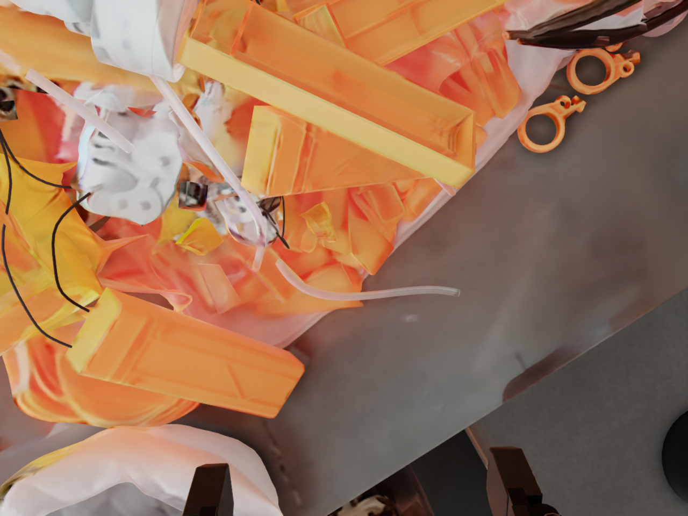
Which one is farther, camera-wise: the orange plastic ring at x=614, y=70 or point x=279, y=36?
orange plastic ring at x=614, y=70

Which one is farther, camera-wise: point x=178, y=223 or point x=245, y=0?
point x=178, y=223

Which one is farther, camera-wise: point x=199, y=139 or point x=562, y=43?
point x=562, y=43

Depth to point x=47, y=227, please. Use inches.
10.8

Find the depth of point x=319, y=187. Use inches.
10.1

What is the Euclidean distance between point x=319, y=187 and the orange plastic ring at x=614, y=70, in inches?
7.2

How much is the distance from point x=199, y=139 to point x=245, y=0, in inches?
2.0

